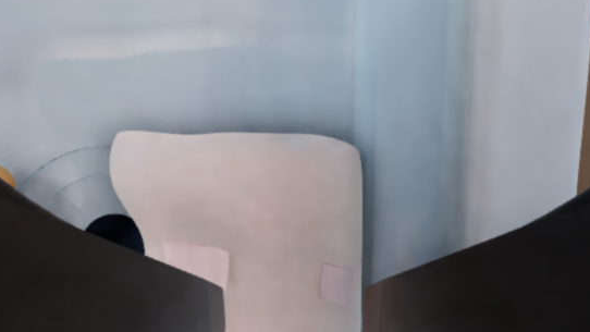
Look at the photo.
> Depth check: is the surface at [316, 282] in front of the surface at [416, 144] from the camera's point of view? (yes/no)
No.
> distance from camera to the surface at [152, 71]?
11 cm.
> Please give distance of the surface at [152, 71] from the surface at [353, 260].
8 cm.
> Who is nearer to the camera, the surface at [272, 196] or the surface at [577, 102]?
The surface at [577, 102].
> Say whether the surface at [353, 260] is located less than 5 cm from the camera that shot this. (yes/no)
No.
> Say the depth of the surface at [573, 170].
8 cm.
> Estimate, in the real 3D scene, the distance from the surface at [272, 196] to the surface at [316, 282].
3 cm.
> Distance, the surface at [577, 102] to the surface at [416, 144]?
3 cm.
